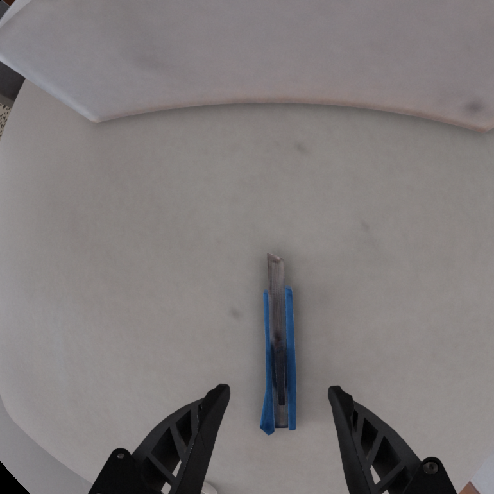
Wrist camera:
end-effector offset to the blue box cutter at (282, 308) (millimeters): 4 to the right, 34 up and 40 forward
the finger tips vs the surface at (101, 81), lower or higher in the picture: lower
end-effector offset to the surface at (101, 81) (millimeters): 110 to the left, 178 up and 30 forward
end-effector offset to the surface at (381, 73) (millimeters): 60 to the right, 173 up and 36 forward
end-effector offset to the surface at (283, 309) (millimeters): 5 to the right, 34 up and 40 forward
